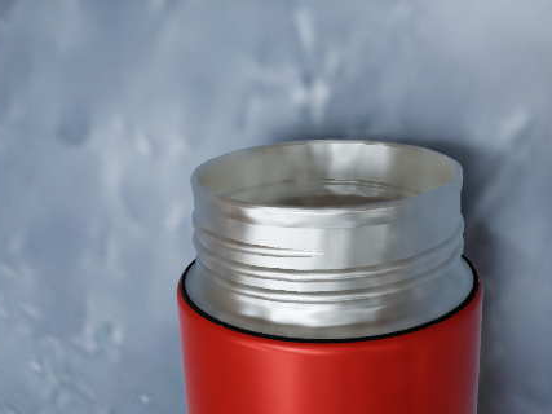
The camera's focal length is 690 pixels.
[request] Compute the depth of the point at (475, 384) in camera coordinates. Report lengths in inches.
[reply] 5.6 in from the camera.
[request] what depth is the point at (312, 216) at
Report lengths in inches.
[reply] Close to 4.6 in.
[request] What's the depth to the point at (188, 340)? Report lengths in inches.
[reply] About 5.5 in.
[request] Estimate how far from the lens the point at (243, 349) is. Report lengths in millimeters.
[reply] That's 125 mm.
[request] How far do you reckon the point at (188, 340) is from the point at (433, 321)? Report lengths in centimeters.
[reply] Somewhere around 4.9 cm.
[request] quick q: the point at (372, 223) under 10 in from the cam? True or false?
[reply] true
